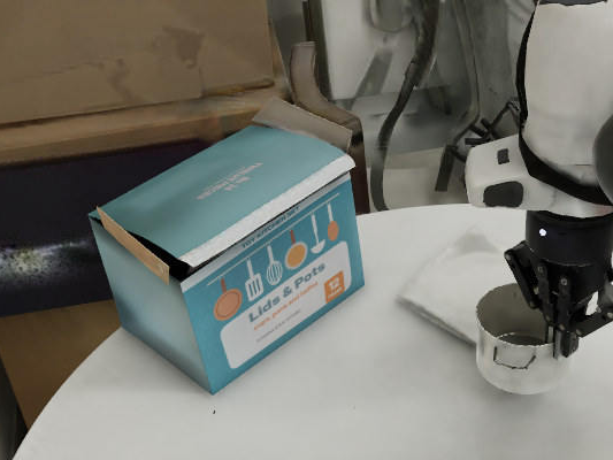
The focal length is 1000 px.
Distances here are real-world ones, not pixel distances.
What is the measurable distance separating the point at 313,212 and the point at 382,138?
56.2cm

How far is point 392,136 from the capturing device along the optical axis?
1805 millimetres

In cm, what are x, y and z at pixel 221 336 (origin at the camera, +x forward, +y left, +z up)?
(99.6, 8.5, -10.6)

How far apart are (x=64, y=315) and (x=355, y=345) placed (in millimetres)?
717

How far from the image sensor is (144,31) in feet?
4.651

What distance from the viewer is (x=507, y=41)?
4.716 feet

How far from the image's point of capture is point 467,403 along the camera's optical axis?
0.978 metres

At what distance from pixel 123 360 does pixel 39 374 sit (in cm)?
66.8

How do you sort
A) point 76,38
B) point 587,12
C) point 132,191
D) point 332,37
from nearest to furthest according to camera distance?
point 587,12
point 132,191
point 76,38
point 332,37

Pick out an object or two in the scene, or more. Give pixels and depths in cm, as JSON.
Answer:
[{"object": "blue box", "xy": [168, 244], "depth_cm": 92.6}]

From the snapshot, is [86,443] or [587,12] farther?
[86,443]

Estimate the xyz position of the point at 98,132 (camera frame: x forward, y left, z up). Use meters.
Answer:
(1.446, 0.301, 0.141)

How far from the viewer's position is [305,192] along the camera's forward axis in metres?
0.988

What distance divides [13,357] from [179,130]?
504 millimetres

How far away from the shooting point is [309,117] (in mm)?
1081

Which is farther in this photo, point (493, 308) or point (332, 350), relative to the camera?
point (332, 350)

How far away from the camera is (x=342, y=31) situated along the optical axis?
1637mm

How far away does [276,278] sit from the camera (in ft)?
3.343
